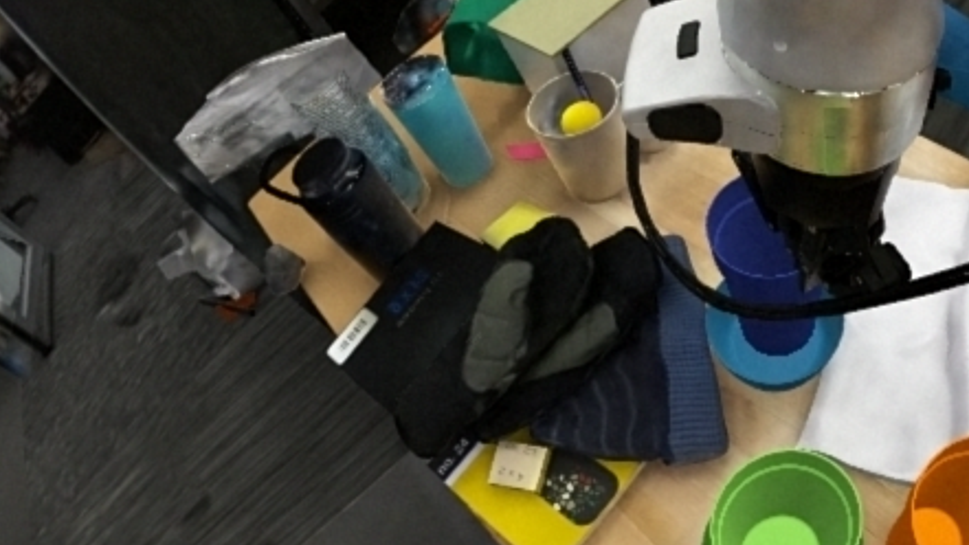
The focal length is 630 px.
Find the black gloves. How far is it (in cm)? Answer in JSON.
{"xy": [548, 337], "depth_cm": 55.8}
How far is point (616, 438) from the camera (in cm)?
49.4
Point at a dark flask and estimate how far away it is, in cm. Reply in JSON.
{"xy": [321, 174], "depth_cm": 61.5}
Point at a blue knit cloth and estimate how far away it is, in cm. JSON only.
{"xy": [658, 376], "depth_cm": 50.5}
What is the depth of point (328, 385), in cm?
208.4
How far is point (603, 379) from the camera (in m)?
0.53
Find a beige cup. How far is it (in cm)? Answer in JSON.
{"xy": [583, 130], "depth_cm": 59.7}
